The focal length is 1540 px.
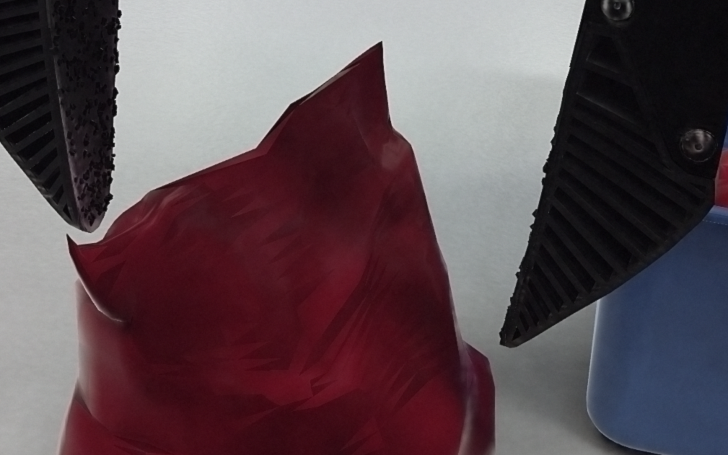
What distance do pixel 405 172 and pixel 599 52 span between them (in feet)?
0.24

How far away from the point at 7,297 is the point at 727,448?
0.19 metres

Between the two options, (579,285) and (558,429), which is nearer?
(579,285)

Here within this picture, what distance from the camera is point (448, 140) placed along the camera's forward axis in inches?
20.54

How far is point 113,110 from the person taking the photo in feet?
0.98

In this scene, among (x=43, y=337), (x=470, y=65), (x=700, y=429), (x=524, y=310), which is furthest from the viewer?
(x=470, y=65)

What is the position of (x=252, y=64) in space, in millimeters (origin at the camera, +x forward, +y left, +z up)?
(560, 41, 59)

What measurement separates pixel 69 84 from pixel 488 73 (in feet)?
1.04

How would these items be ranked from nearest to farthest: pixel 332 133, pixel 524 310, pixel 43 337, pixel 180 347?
pixel 180 347 → pixel 524 310 → pixel 332 133 → pixel 43 337

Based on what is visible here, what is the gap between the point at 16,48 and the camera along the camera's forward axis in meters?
0.28

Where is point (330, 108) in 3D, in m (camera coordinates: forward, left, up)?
(0.303, 0.007, 0.023)

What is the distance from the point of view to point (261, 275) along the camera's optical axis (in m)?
0.27

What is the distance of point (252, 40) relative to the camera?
58.1 cm

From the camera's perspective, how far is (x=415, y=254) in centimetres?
29.9

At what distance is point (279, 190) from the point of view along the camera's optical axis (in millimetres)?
282

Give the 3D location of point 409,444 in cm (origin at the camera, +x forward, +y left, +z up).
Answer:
(27.6, -0.8, -3.9)

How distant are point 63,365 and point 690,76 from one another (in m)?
0.20

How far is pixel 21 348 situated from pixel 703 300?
166mm

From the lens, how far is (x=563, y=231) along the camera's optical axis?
259 mm

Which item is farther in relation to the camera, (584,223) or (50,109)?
(50,109)

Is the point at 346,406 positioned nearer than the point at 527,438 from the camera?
Yes

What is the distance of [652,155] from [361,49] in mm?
347

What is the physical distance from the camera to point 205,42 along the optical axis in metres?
0.57
